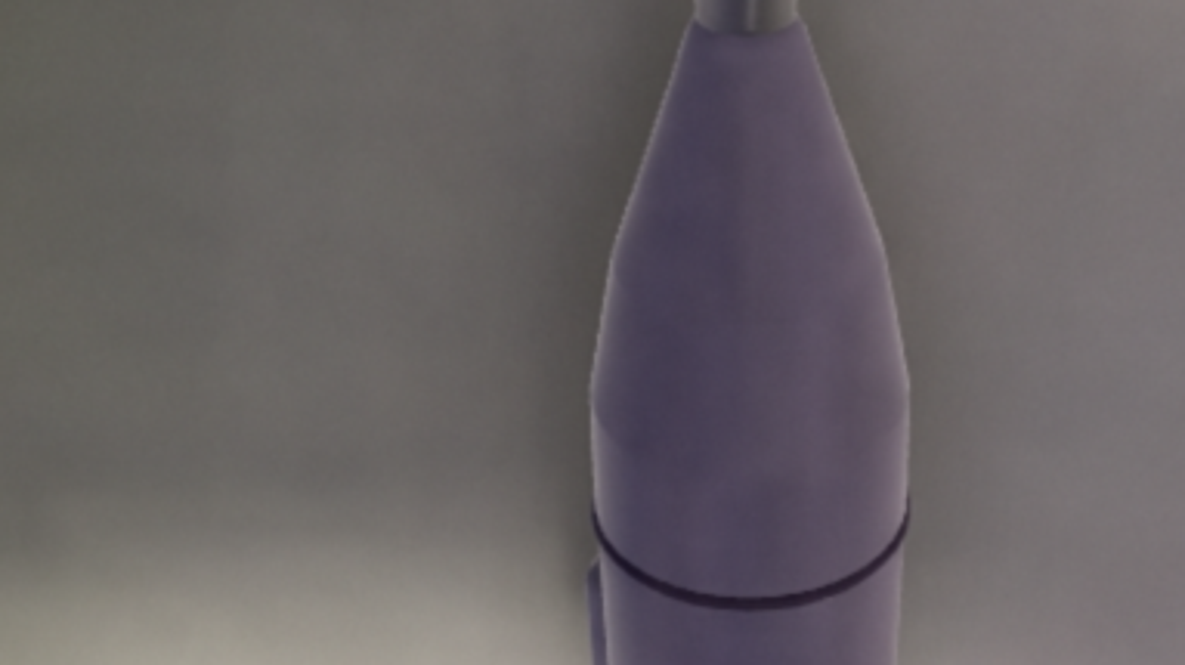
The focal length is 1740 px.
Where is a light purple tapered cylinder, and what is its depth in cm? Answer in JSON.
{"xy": [737, 456], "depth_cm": 10.6}
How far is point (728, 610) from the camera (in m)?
0.113
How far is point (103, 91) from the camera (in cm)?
11.3
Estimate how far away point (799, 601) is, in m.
0.113
